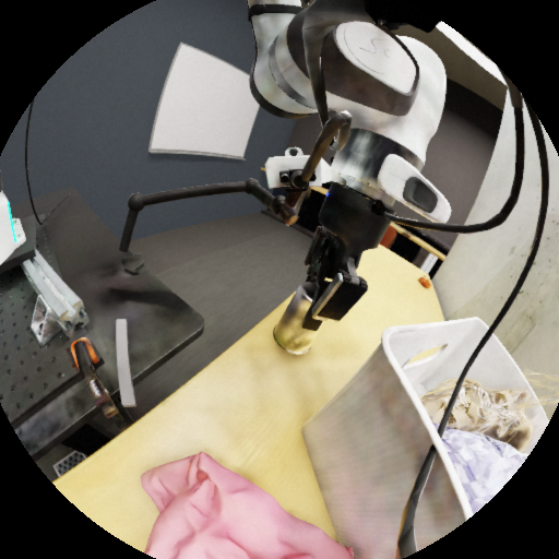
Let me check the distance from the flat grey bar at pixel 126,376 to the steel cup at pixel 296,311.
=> 0.222 meters
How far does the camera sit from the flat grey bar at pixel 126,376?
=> 0.171 meters
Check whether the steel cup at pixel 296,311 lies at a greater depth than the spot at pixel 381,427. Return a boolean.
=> true
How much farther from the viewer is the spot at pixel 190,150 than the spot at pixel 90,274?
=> 1.308 meters
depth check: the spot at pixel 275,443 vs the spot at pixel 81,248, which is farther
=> the spot at pixel 81,248
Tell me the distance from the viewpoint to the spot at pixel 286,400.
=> 0.230 meters
